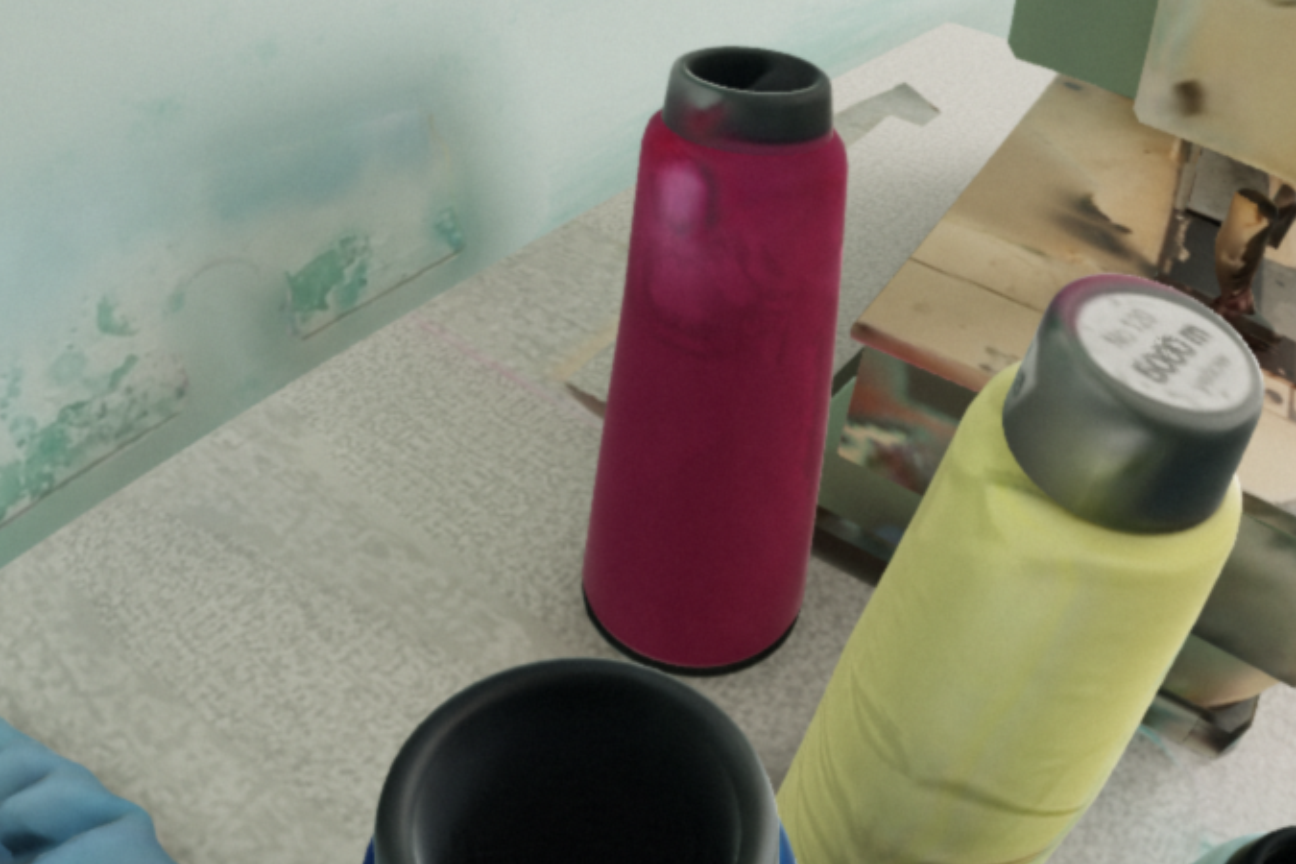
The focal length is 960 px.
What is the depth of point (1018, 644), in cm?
13.0
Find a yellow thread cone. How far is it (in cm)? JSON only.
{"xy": [1108, 473], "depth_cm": 11.4}
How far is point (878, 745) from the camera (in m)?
0.163
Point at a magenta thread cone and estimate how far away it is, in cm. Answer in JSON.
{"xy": [703, 258], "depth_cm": 20.2}
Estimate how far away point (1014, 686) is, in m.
0.134
